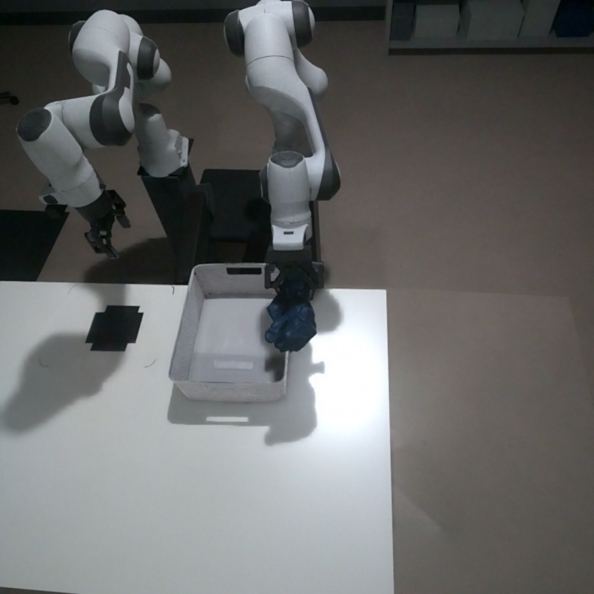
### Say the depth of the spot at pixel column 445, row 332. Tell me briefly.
Approximately 2.18 m.

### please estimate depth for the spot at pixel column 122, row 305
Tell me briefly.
The spot at pixel column 122, row 305 sits about 1.46 m away.

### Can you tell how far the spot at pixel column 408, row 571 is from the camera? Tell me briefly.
Its depth is about 1.69 m.

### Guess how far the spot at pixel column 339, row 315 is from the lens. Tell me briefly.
Maybe 1.39 m.

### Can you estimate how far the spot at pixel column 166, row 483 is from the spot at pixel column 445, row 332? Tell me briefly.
Around 1.43 m, point to point.

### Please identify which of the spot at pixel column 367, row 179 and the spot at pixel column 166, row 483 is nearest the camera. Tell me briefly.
That's the spot at pixel column 166, row 483.

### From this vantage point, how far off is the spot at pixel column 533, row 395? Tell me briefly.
Close to 2.00 m.

